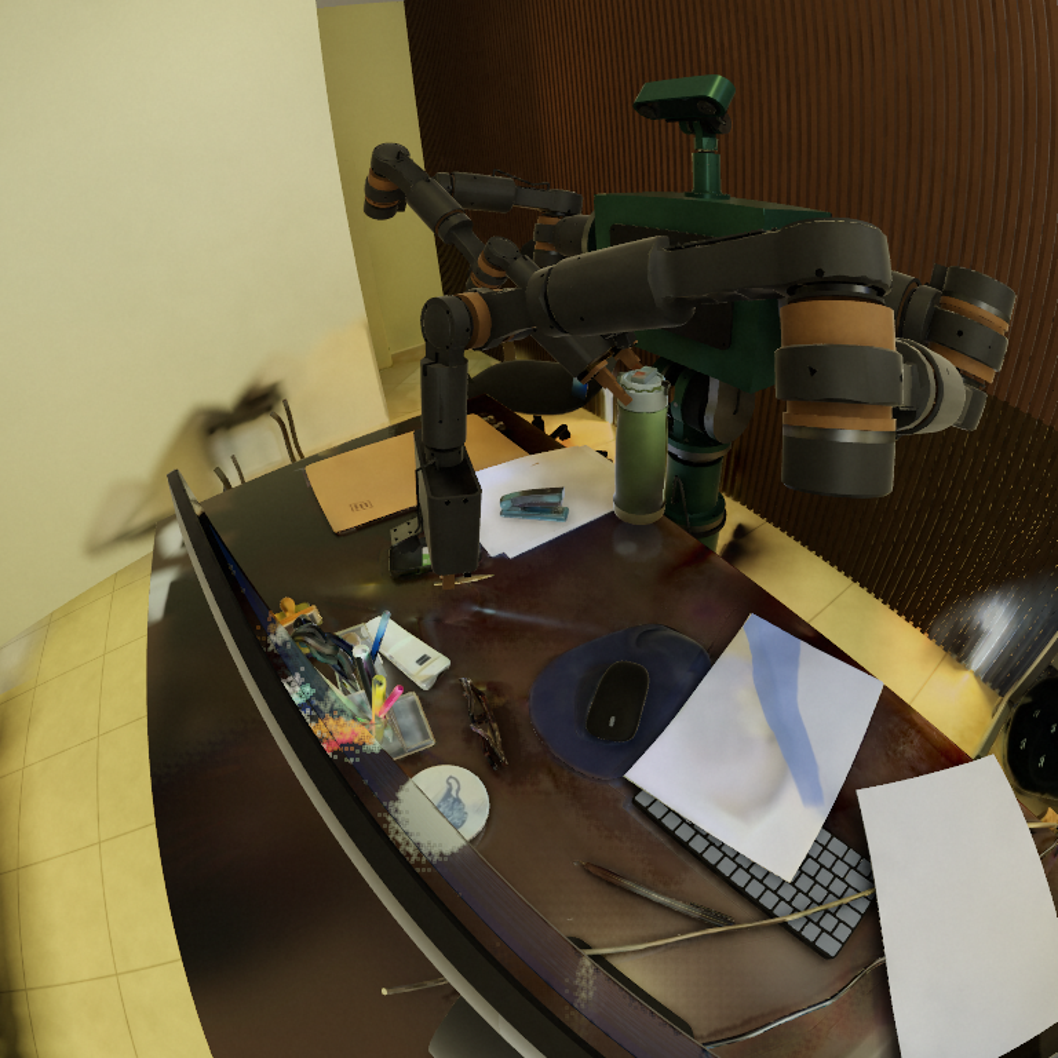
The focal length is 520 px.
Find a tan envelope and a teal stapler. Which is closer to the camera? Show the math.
Tan envelope: at (372, 491), depth ≈ 98.0 cm
Teal stapler: at (521, 502), depth ≈ 86.6 cm
Compare the depths: 86.6 < 98.0
Closer: teal stapler
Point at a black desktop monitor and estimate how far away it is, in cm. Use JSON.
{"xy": [387, 838], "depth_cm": 7.4}
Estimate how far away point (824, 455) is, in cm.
23.0
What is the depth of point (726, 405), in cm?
74.2
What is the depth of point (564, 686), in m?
0.610
